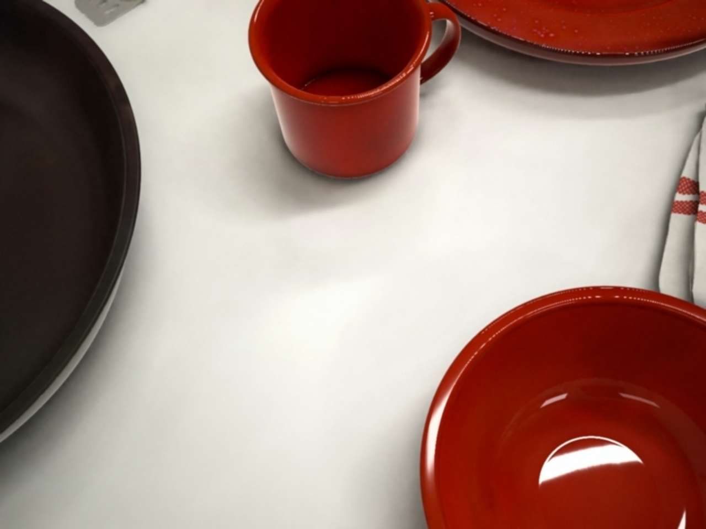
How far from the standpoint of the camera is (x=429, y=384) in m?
0.403

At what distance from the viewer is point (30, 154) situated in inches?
18.54

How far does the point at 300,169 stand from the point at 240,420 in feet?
0.482

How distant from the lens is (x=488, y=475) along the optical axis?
0.372 m

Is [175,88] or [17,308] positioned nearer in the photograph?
[17,308]

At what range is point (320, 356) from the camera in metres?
0.413

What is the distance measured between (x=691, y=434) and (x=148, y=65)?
0.371 meters

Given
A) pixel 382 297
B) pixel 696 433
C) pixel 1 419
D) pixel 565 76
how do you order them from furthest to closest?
pixel 565 76
pixel 382 297
pixel 696 433
pixel 1 419

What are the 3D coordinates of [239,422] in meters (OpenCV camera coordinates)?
(-0.057, 0.079, 0.401)

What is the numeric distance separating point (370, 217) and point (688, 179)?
17.2cm

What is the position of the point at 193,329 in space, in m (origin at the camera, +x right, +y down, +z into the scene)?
(-0.084, 0.034, 0.423)

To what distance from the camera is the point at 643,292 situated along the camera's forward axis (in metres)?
0.352

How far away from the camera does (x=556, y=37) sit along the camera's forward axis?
0.451m

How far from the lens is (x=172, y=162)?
468 millimetres

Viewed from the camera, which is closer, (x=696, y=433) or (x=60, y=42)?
(x=696, y=433)

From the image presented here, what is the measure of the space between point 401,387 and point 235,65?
0.227 meters

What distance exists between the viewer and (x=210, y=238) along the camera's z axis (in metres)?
0.446

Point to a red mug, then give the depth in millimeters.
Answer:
(355, 65), 485 millimeters
